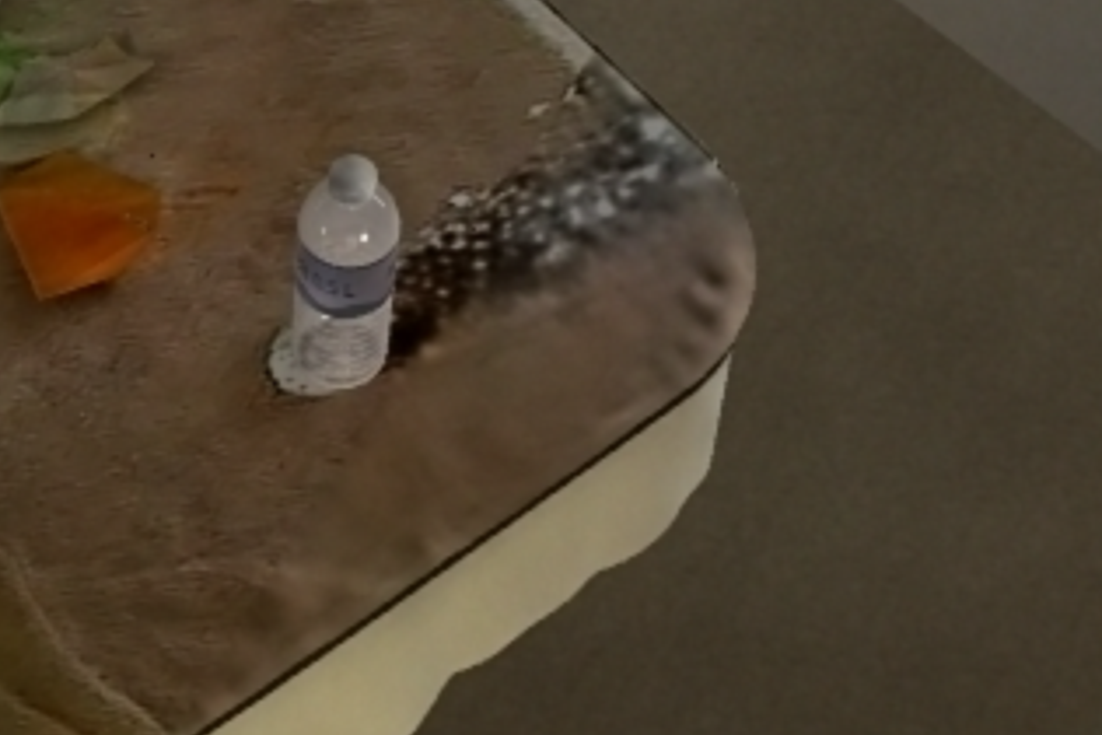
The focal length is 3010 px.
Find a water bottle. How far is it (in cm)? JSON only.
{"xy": [341, 278], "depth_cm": 182.4}
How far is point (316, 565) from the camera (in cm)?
186.8
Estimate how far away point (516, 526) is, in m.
1.93
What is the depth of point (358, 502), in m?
1.89
